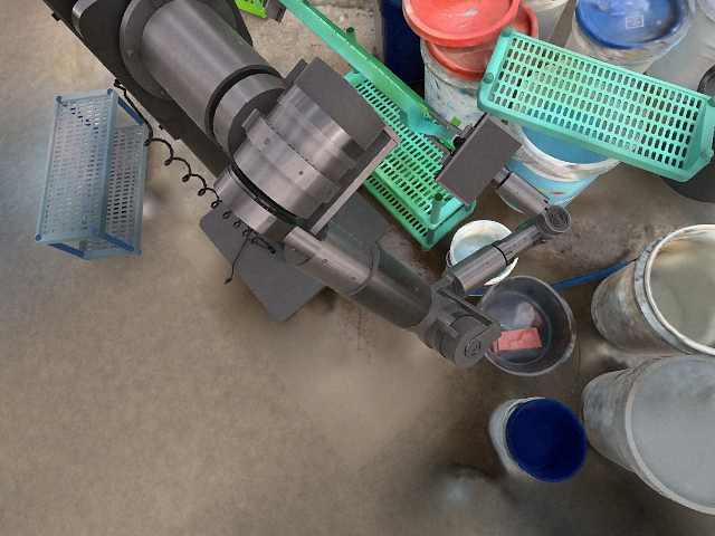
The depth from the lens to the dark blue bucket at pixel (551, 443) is 1.073 meters.
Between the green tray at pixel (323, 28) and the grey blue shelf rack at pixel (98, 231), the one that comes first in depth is the green tray.
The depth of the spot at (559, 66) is 1.016 meters.
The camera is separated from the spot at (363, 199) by 1.363 meters.
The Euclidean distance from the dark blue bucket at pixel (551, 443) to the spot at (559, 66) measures 0.979 meters.
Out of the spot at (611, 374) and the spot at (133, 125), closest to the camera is the spot at (611, 374).
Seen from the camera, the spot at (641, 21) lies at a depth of 1.153 meters.
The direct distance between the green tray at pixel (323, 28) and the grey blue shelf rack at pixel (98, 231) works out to 0.940 meters.
